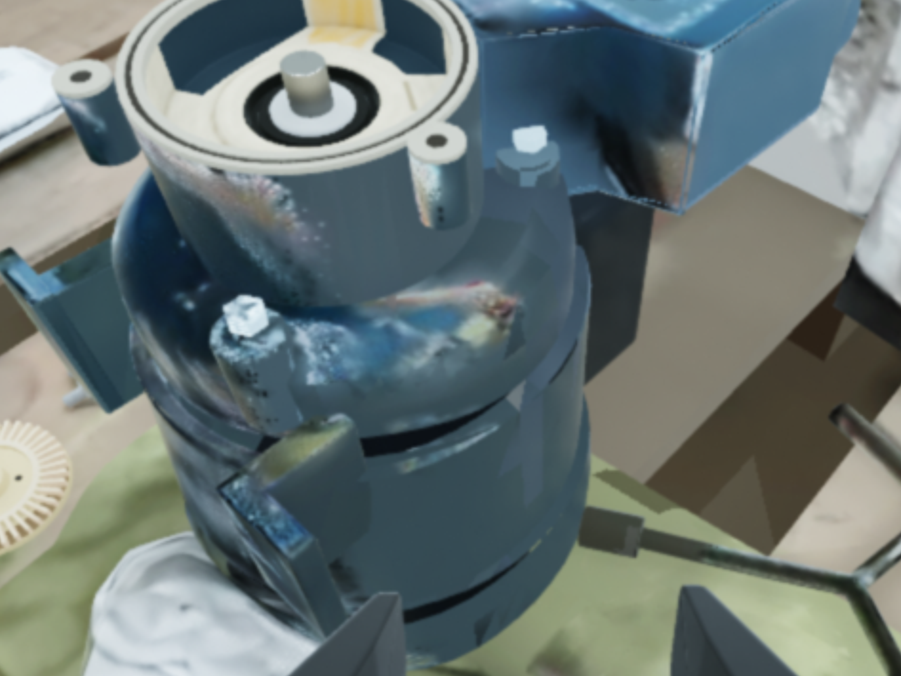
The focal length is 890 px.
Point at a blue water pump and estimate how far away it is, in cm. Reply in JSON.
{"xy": [324, 271], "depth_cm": 19.7}
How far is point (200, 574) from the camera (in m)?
0.297
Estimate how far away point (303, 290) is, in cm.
20.2
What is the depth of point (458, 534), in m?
0.259
